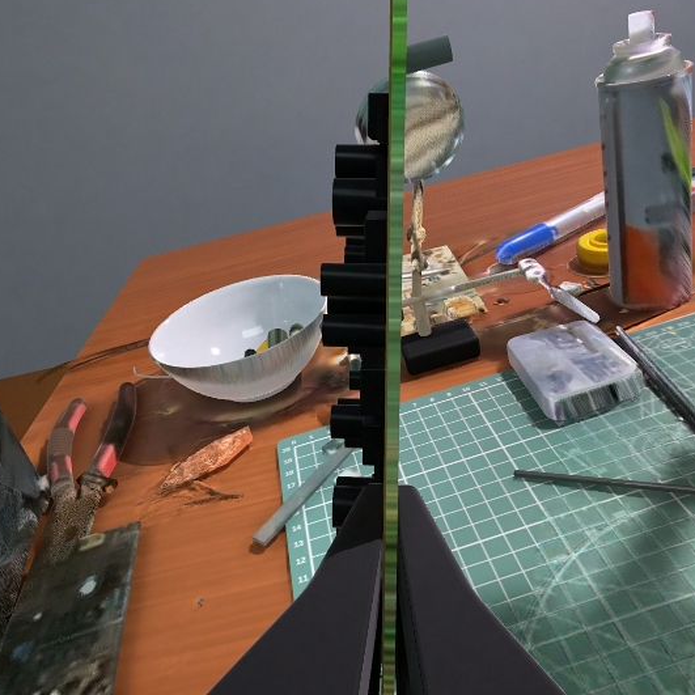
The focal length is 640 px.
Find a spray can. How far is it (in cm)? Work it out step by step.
Position in the image: (640, 228)
Edge pixels: (643, 309), (644, 10)
Size in pixels = sqrt((644 - 643)**2 + (309 - 10)**2) = 299 px
True size ~ 16.2 cm
Depth = focal length * true size / size in pixels = 640 * 16.2 / 299 = 34.7 cm
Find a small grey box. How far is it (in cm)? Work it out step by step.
Position in the image: (552, 373)
Edge pixels: (523, 384), (622, 350)
Size in pixels = sqrt((622 - 523)**2 + (384 - 350)**2) = 105 px
True size ~ 5.2 cm
Depth = focal length * true size / size in pixels = 640 * 5.2 / 105 = 31.7 cm
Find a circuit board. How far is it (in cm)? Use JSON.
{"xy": [373, 212], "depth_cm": 12.1}
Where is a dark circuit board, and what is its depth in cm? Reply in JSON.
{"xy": [51, 643], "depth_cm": 25.6}
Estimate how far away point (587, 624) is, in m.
0.218
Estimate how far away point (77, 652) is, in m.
0.249
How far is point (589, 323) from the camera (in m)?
0.357
